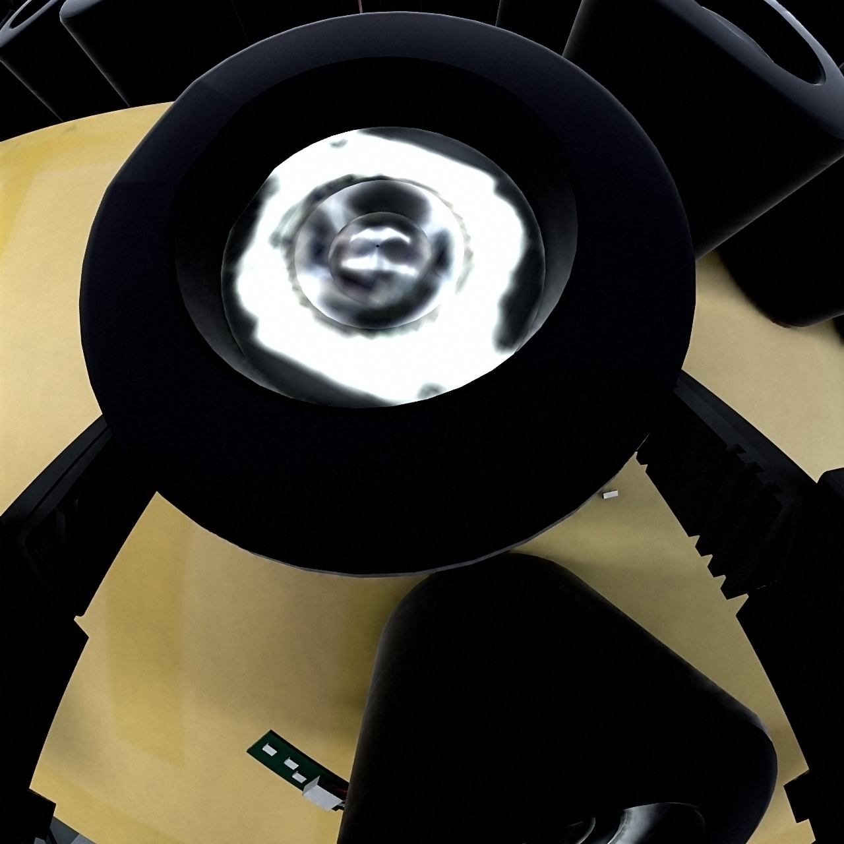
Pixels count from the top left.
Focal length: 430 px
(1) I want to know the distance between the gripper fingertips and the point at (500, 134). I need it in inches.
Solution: 1.9 in
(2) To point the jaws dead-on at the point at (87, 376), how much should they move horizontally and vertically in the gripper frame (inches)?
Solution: 5.6 in left, then 1.0 in down
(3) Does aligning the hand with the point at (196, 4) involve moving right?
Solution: nope
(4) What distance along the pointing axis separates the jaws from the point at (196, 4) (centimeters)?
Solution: 15.3 cm
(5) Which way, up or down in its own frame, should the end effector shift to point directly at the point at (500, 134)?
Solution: up
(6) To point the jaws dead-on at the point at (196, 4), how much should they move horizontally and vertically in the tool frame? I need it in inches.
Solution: 4.1 in left, then 6.1 in up
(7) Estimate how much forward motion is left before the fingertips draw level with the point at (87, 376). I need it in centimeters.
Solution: 8.3 cm
